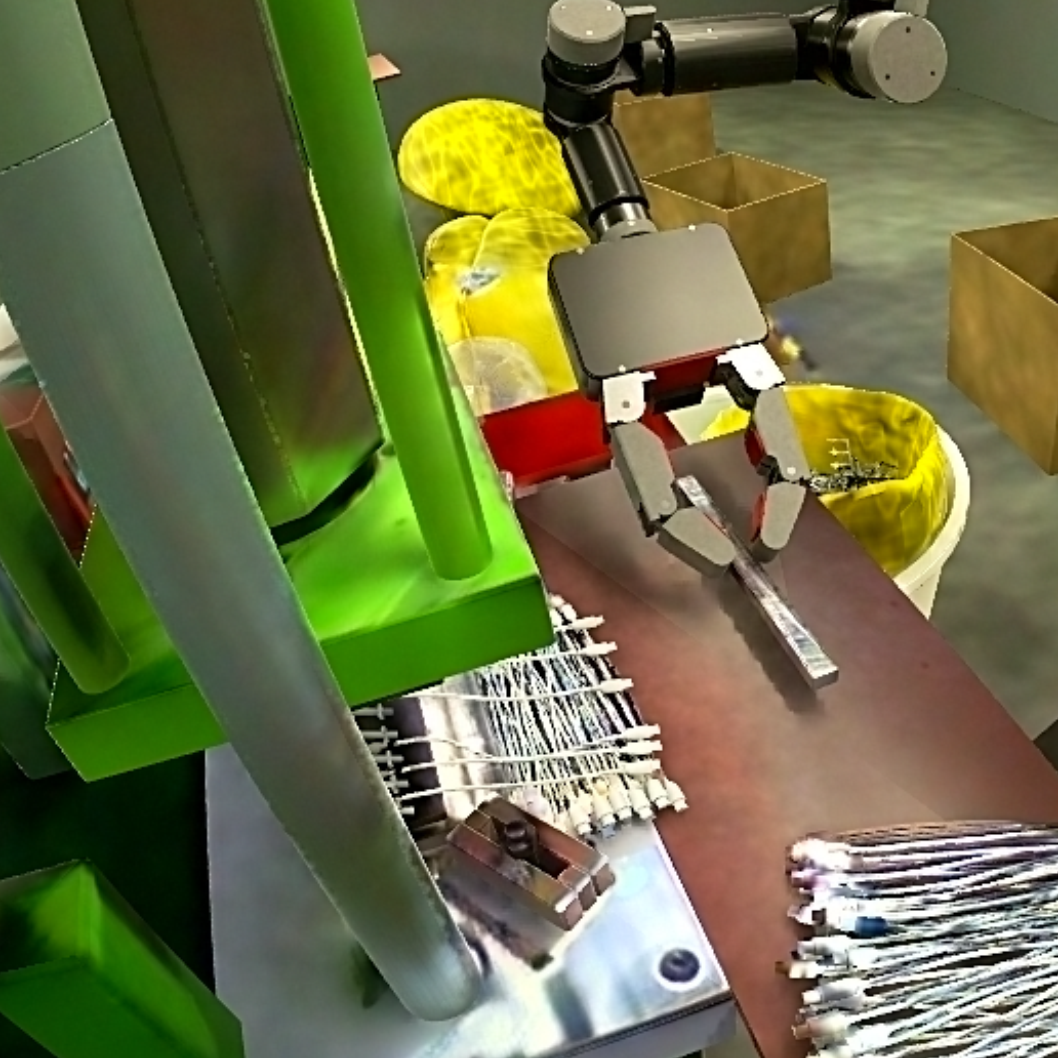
Question: Quick check: width of the slotted metal clamp at (x=513, y=821)?
[A] 7.8 centimetres
[B] 2.8 centimetres
[C] 4.7 centimetres
[D] 1.7 centimetres
Answer: [C]

Question: Which is the far one, the grey metal bar at (x=774, y=609) or the green machine at (x=185, y=1024)?
[A] the green machine
[B] the grey metal bar
Answer: [B]

Question: Range to the slotted metal clamp at (x=513, y=821)?
[A] 51.1 centimetres
[B] 32.7 centimetres
Answer: [A]

